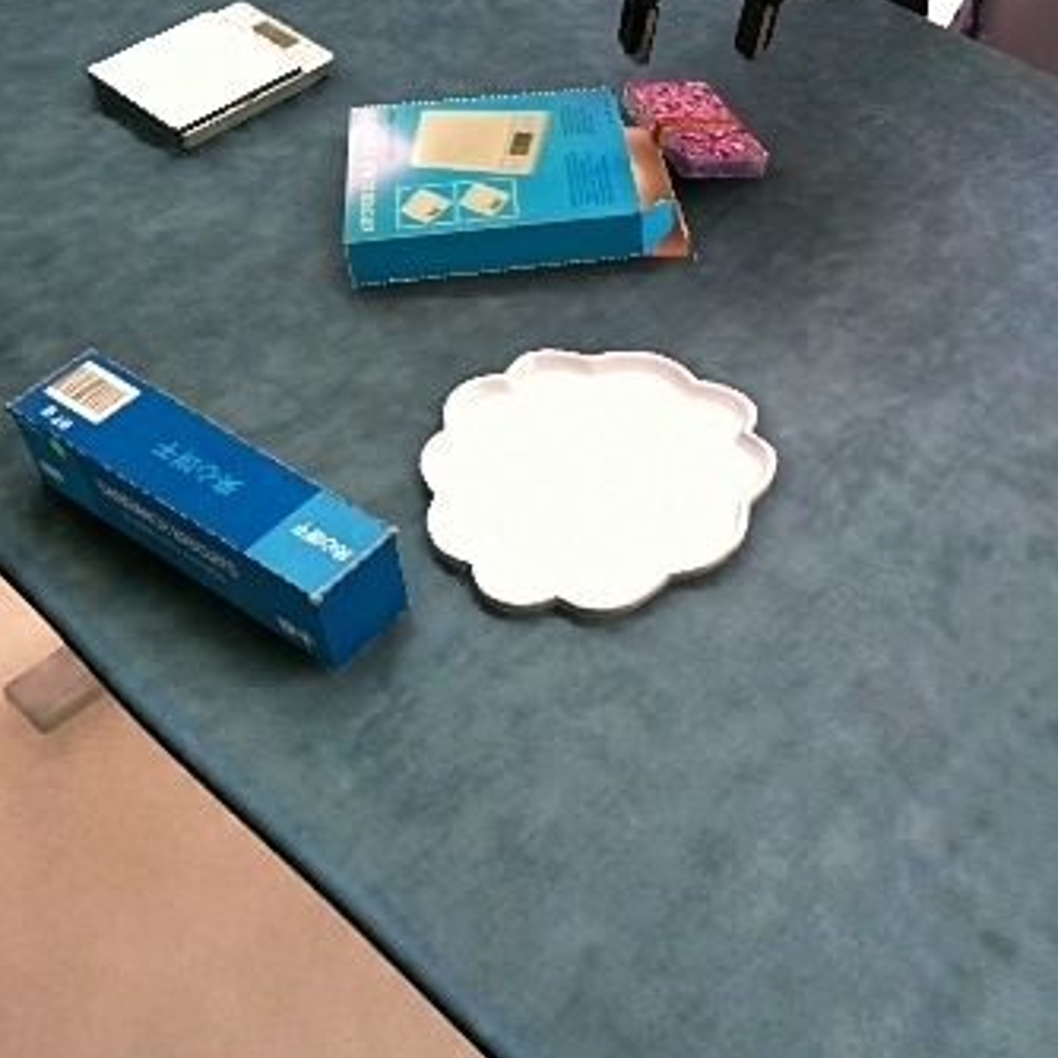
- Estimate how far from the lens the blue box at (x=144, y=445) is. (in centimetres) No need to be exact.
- Its depth is about 74 centimeters.
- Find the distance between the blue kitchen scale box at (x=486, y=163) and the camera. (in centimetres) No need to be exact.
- I'd say 92 centimeters.
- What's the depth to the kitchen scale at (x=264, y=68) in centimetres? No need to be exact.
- The depth is 101 centimeters.
